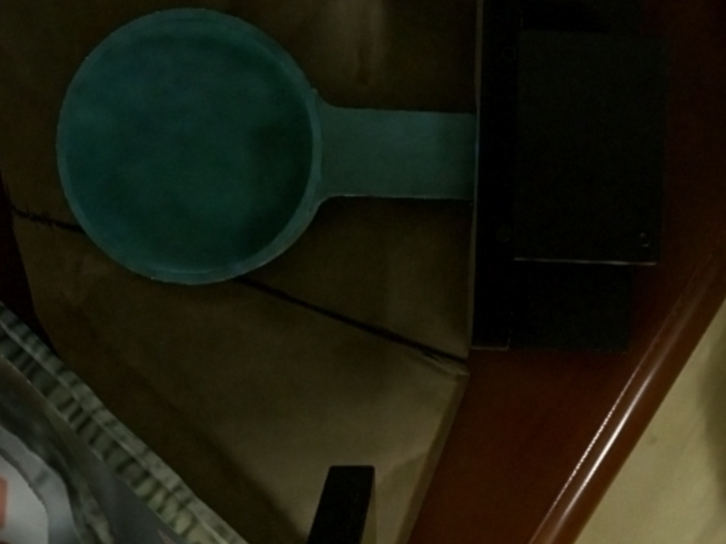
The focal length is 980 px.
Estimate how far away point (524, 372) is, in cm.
28.7
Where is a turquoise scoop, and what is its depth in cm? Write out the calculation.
Pixel: (572, 183)
Opposite edges: (57, 132), (664, 157)
Apparent span = √((664 − 57)² + (157 − 132)²) = 608 px
Physical span ≈ 16.1 cm
Depth = focal length × physical span ÷ apparent span = 980 × 16.1 ÷ 608 = 26.0 cm
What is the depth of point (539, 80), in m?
0.235
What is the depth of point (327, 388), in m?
0.288
